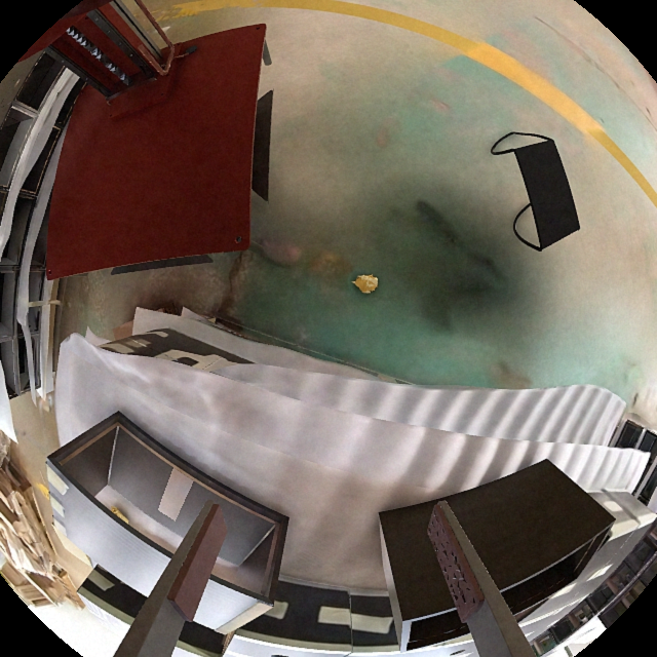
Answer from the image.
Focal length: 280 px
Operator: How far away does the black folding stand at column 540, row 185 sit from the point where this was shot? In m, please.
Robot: 0.445 m.
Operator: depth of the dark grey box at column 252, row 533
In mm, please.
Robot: 245 mm.
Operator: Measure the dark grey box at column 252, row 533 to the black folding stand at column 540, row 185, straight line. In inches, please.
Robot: 31.5 in.
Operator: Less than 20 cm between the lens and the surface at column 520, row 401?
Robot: No.
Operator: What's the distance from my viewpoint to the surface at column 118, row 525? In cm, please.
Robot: 13.4 cm.
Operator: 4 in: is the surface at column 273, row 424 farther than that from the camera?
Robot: Yes.
